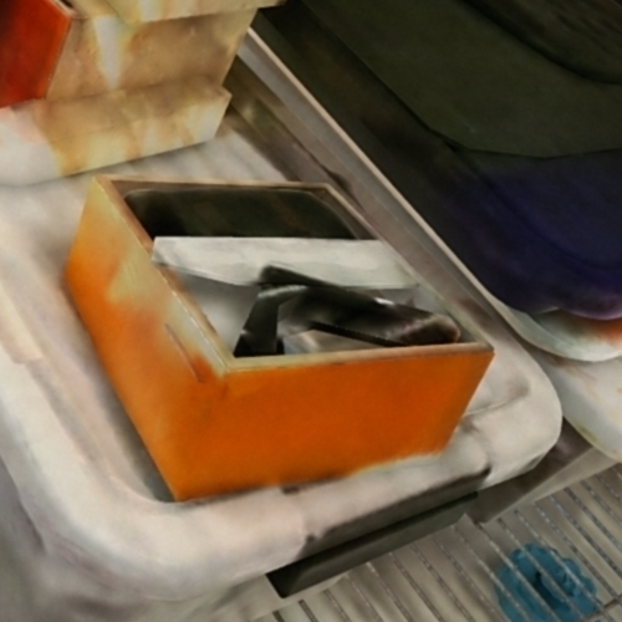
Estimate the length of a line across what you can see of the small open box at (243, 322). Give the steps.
Real span ≈ 15.1 cm
Edges: (93, 344), (441, 295)
Apparent span = √((441 - 93)² + (344 - 295)²) = 351 px
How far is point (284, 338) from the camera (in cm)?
40.3
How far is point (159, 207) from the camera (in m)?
0.444
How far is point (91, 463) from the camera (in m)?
0.377
